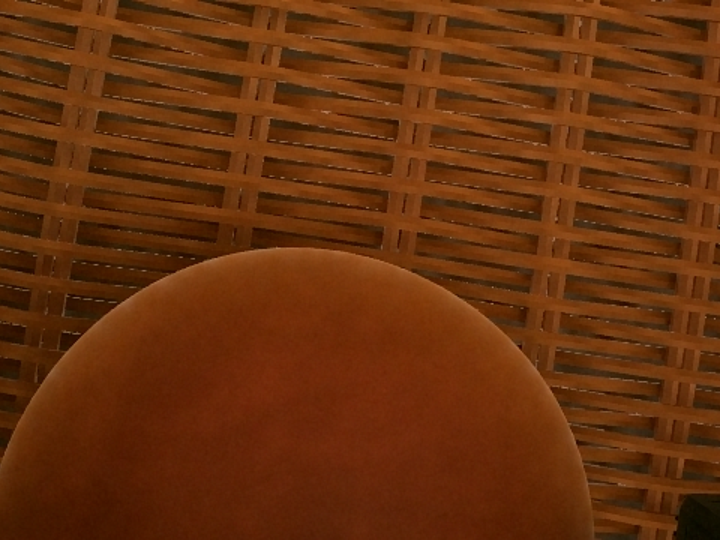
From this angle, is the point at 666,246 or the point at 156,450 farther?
the point at 666,246

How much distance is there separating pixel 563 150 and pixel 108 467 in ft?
0.269

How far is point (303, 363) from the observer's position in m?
0.091

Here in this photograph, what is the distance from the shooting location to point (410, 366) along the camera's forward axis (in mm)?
94

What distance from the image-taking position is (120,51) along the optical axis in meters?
0.143

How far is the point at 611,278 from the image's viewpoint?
145mm

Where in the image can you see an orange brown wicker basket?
[689,314]

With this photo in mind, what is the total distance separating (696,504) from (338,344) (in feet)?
0.156

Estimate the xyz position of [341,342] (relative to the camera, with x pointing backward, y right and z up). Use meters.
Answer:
(-0.093, -0.002, -0.007)

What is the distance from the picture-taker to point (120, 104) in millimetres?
139

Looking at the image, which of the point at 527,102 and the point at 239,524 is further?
the point at 527,102

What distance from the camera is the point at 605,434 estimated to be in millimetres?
145

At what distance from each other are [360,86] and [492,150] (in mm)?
21

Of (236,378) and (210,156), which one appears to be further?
(210,156)

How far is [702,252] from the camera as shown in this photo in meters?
0.146

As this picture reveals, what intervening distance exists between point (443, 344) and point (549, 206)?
53 mm

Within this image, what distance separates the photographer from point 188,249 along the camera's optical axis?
14.0 centimetres

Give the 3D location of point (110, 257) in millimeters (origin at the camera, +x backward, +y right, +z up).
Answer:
(-139, -35, 2)
